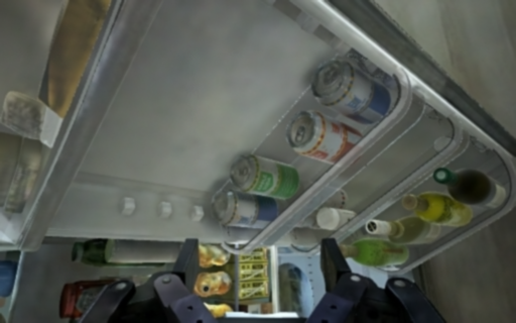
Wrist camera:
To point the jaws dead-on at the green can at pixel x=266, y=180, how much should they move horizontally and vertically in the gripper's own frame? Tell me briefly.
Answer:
Go 0.5 in to the right and 2.6 in down.
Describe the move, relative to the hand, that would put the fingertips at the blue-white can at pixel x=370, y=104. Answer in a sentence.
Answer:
I can touch the blue-white can at pixel x=370, y=104 with my fingertips by moving 6.2 in to the right, 2.5 in up and 10.6 in forward.
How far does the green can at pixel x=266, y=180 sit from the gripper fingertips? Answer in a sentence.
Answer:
Right now, the green can at pixel x=266, y=180 is 13.0 in from the gripper tips.
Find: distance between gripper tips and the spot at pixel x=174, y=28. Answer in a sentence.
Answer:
The distance separating the spot at pixel x=174, y=28 from the fingertips is 10.7 in.
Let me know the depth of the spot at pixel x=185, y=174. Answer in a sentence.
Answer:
The estimated depth of the spot at pixel x=185, y=174 from the camera is 21.7 in.
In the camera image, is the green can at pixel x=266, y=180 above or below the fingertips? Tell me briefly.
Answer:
The green can at pixel x=266, y=180 appears above the fingertips in the camera image.
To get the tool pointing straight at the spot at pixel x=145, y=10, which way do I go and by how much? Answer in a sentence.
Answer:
In the plane at right angles to the fingers, the tool must move to align with the spot at pixel x=145, y=10 by 3.1 in to the left and 5.7 in up.
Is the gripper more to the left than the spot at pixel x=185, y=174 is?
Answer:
No
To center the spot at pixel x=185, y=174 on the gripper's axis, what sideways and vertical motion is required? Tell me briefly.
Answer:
Go 5.0 in to the left and 2.4 in down.
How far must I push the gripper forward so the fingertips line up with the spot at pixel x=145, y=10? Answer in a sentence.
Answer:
Only counting the approach direction, the spot at pixel x=145, y=10 is forward of the fingertip plane by 2.1 in.
